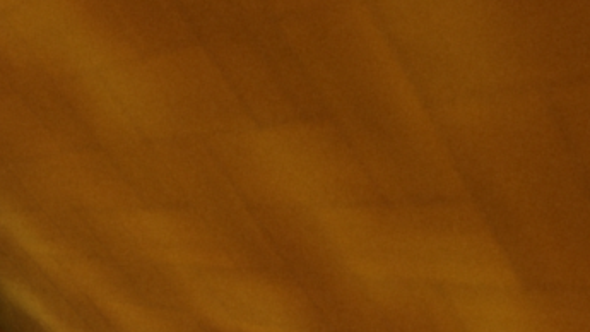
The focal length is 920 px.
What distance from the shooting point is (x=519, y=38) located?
4.09 inches

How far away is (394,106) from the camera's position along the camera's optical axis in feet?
0.403

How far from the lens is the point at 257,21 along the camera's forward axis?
0.416 ft

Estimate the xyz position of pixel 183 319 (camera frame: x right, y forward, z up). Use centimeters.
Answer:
(-2.7, 22.0, -3.7)

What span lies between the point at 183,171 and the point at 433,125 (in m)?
0.061

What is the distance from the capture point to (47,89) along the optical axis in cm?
17.8

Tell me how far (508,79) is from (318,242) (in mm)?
58

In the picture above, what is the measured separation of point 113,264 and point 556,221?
5.12 inches

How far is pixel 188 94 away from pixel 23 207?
0.102 metres

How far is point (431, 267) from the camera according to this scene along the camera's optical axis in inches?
5.64

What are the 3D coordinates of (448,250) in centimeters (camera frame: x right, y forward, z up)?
(2.2, 13.8, -1.3)

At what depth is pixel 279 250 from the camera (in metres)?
0.168

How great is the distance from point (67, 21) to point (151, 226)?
55 mm

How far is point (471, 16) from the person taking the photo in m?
0.105

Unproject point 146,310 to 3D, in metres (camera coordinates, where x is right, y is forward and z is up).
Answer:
(-0.038, 0.232, -0.037)

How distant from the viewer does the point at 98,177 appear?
0.632ft

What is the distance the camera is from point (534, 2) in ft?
0.326
